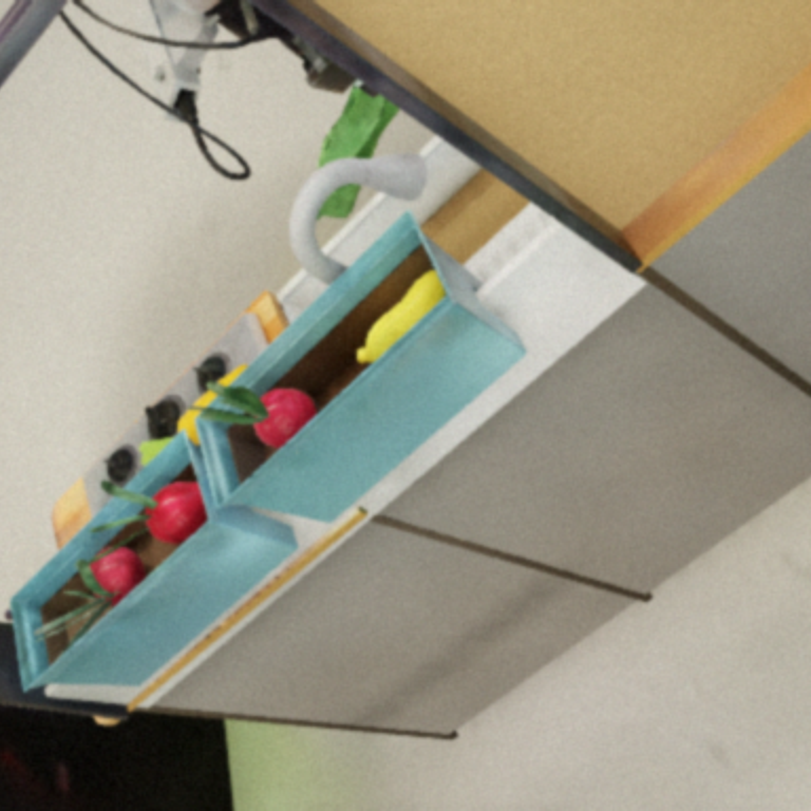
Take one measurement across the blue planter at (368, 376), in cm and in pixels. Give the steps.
True size ≈ 25.9 cm
Edge pixels: (237, 504), (474, 274)
Size in the image = √((474 − 237)² + (504 − 274)²) = 330 px
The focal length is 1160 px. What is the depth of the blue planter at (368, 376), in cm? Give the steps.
Depth = focal length × true size / size in the image = 1160 × 25.9 / 330 = 91.0 cm
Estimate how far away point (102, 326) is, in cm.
244.1
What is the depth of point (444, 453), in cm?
103.3
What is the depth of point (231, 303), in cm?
217.9
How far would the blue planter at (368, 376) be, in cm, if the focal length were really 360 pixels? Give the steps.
Depth = focal length × true size / size in the image = 360 × 25.9 / 330 = 28.3 cm
